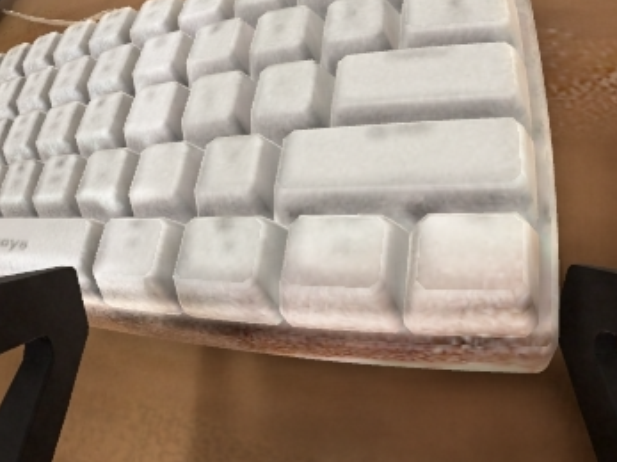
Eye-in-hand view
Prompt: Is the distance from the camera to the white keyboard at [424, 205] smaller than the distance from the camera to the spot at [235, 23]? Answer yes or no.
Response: Yes.

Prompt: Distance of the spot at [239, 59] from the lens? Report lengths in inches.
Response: Roughly 4.8in.

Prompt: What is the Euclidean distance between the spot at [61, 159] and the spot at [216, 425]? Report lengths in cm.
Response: Roughly 8.3cm.

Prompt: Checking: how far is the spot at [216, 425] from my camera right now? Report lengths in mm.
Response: Roughly 109mm.

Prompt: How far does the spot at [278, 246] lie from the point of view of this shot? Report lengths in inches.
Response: Roughly 3.9in.

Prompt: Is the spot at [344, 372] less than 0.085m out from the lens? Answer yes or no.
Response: No.

